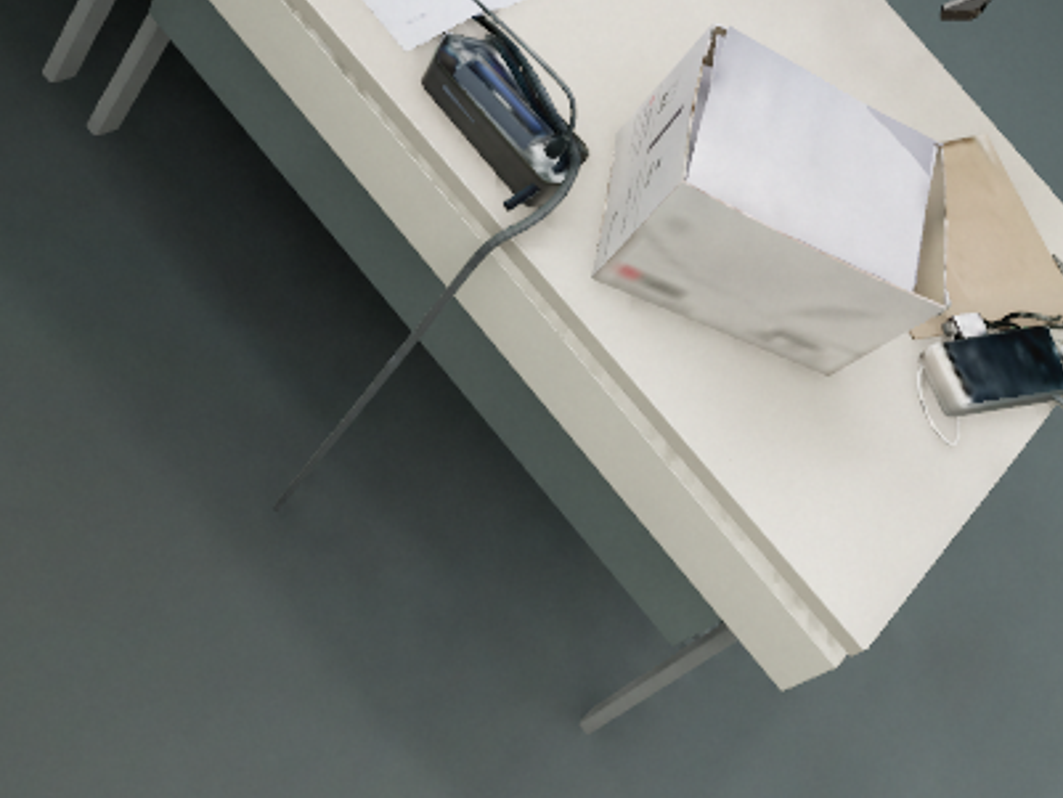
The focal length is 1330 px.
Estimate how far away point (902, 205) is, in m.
1.48
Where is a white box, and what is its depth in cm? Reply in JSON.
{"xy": [767, 237], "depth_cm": 136.1}
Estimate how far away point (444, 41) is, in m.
1.48
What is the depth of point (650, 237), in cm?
139.9
